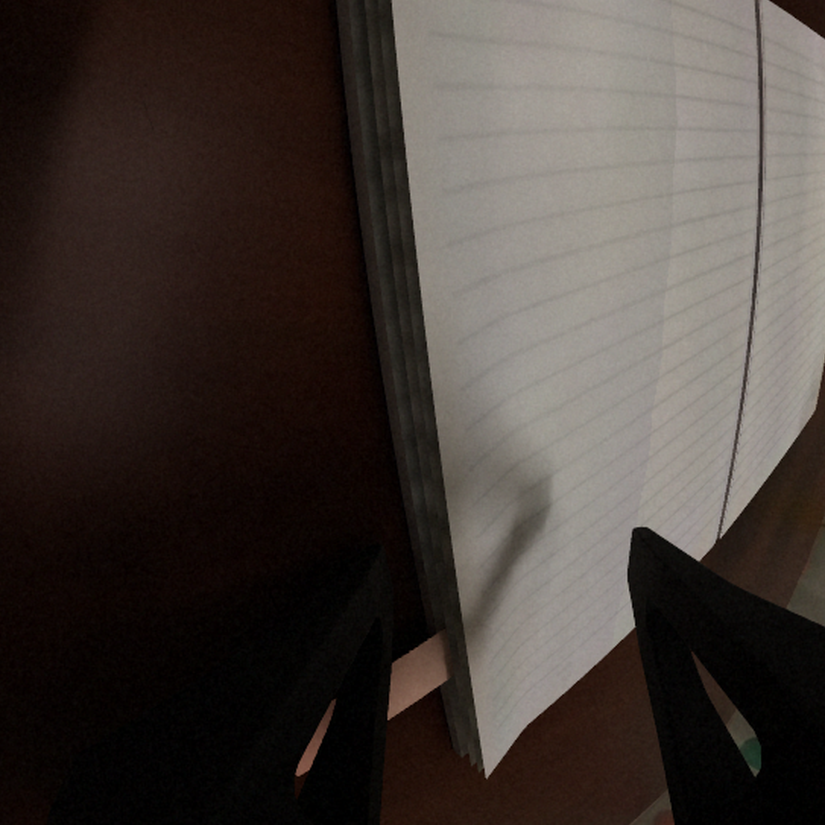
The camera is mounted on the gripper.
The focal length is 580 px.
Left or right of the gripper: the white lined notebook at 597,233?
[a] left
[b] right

b

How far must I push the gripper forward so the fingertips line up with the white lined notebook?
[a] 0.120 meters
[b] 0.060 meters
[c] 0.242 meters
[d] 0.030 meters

d

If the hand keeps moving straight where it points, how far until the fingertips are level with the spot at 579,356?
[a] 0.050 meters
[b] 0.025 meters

b

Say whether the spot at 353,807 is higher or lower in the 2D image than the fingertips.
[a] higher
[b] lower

b

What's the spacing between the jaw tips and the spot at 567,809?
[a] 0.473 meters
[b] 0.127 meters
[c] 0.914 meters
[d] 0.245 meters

d

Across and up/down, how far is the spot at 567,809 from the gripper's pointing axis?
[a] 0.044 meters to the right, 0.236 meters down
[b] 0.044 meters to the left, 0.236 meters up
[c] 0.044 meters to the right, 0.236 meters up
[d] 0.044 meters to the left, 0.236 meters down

a

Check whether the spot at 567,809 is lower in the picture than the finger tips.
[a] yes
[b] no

a

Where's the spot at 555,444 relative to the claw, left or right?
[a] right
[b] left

a

